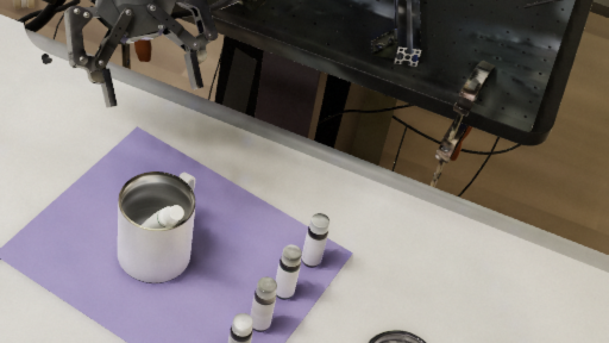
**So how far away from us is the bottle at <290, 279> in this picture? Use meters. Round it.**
1.2 metres

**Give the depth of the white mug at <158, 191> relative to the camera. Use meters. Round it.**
1.2 metres

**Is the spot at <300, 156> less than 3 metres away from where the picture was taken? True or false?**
true

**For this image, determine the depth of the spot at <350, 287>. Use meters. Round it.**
1.3 metres

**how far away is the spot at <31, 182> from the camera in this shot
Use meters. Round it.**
1.3 metres

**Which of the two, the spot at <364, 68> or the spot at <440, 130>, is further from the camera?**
the spot at <440, 130>

